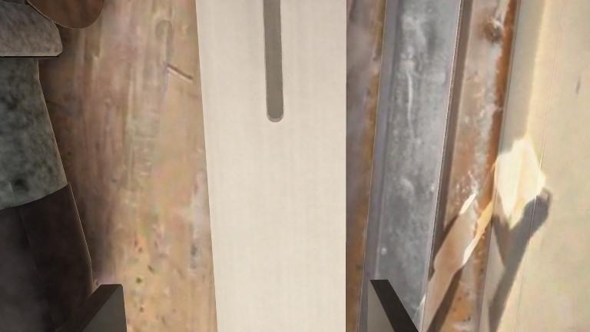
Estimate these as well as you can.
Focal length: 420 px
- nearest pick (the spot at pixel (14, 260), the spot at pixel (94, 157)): spot at pixel (14, 260)
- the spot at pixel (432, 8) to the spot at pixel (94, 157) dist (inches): 9.8
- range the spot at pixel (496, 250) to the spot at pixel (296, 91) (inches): 7.5
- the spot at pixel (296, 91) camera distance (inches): 9.3
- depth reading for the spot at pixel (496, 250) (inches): 11.9
